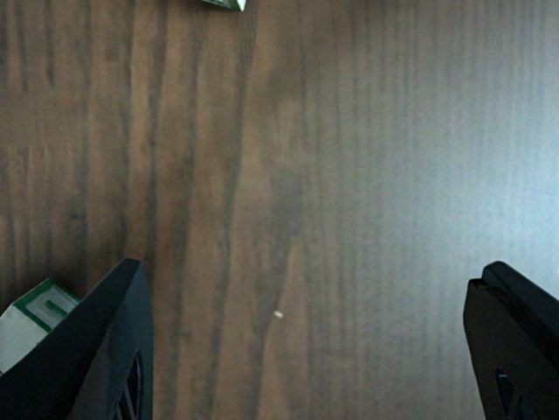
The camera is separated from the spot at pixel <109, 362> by 7.0 centimeters.
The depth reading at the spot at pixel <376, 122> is 19.1 centimeters.
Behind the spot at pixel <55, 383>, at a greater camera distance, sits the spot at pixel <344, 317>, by 14.2 centimeters.
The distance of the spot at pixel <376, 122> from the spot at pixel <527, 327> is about 12.1 centimeters.
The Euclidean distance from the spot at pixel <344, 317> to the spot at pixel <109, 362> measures 13.8 centimeters.
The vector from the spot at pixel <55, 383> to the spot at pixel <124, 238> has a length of 14.1 centimeters.
